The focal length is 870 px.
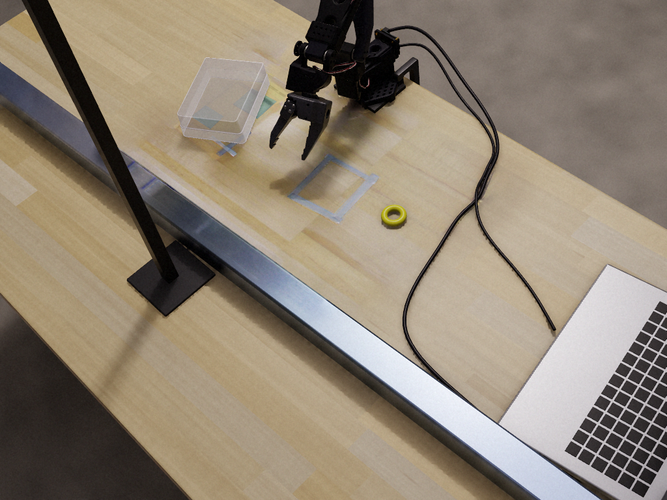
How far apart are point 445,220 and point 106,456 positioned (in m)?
1.139

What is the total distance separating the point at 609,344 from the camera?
1.167m

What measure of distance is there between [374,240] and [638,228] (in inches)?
15.37

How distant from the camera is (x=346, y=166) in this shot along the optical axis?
142.4 centimetres

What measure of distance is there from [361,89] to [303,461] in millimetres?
657

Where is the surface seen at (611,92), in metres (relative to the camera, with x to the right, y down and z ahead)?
(0.808, -0.457, 2.532)

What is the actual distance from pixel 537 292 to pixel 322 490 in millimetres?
412

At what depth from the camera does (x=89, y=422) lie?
6.933 feet

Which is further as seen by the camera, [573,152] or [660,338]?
[573,152]

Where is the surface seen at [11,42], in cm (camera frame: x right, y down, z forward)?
(-63.7, -41.0, 172.4)

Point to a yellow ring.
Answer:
(399,220)

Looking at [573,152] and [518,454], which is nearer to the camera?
[518,454]

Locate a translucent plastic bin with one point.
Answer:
(238, 100)

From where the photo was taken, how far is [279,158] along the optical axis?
1.454 meters

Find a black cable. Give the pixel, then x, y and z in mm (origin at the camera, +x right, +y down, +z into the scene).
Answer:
(423, 269), at (132, 29, 1280)

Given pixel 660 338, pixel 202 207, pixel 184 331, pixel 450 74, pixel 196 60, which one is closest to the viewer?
pixel 660 338

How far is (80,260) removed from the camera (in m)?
1.379

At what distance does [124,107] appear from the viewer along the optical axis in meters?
1.573

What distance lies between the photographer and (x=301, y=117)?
1336 mm

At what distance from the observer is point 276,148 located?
1469mm
